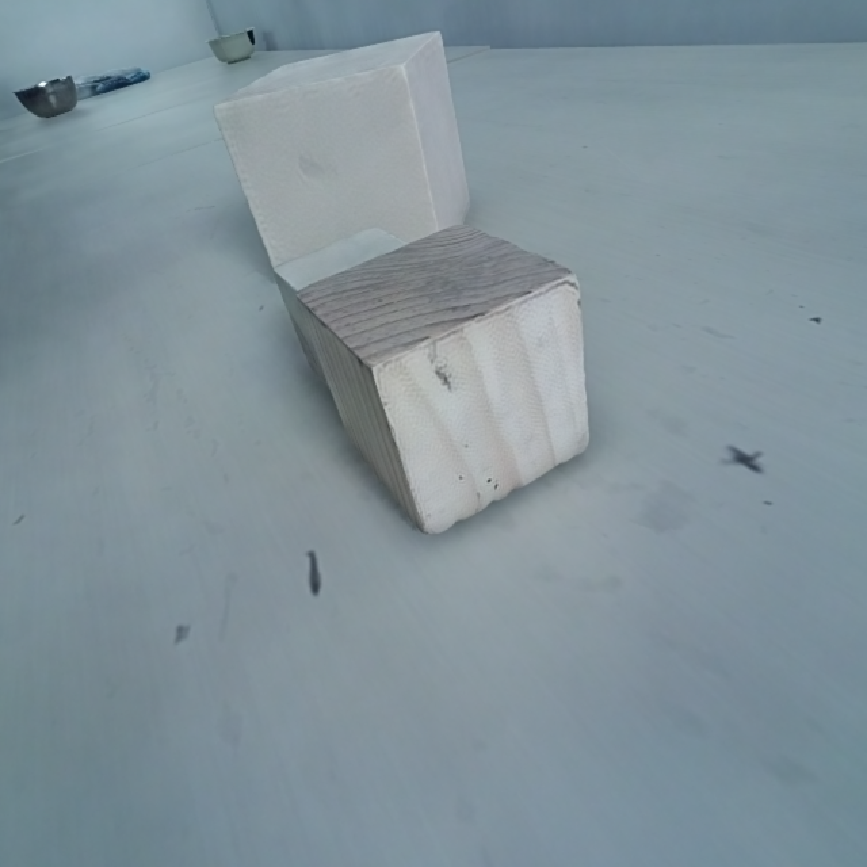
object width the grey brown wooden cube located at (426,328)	66 mm
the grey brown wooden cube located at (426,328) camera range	121 mm
